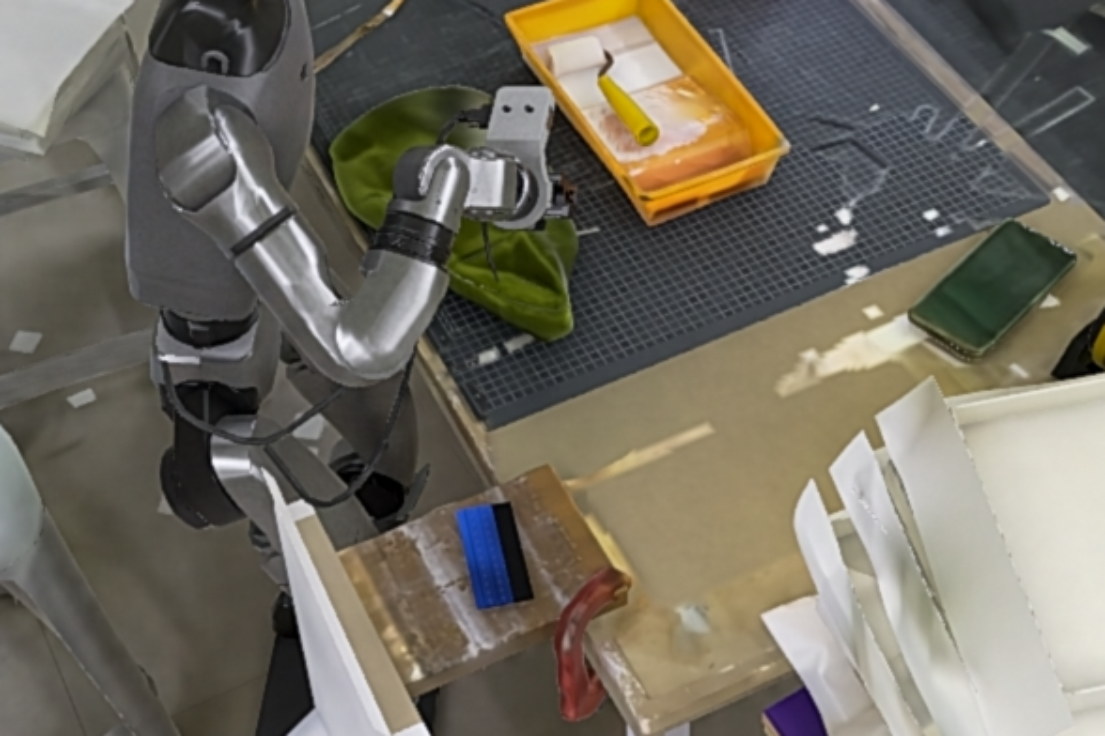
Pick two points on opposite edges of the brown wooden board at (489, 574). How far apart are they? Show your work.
Physical size ≈ 19.2 cm
Opposite edges: (374, 626), (591, 529)
Size in the image = sqrt((591 - 374)^2 + (626 - 529)^2) = 238 px
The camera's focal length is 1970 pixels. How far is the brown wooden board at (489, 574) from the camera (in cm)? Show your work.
Depth = focal length * physical size / size in the image = 1970 * 19.2 / 238 = 158.9 cm
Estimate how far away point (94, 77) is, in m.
2.400
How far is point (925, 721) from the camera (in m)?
1.358
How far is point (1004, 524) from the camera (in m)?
1.338
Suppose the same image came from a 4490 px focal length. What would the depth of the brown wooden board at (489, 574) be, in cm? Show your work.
Depth = focal length * physical size / size in the image = 4490 * 19.2 / 238 = 362.2 cm
